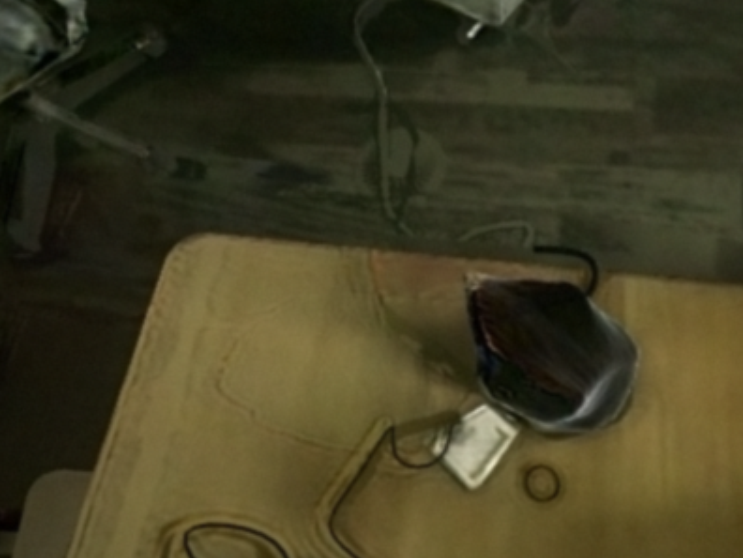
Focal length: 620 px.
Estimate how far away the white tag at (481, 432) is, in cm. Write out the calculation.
Actual size: about 6.6 cm
Endpoints: (454, 472), (498, 409)
Size in pixels = sqrt((498 - 454)^2 + (472 - 409)^2) = 77 px
Depth = focal length * actual size / size in pixels = 620 * 6.6 / 77 = 53.1 cm
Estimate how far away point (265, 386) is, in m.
0.610
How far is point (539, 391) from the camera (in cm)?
41.3
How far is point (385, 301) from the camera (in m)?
0.622
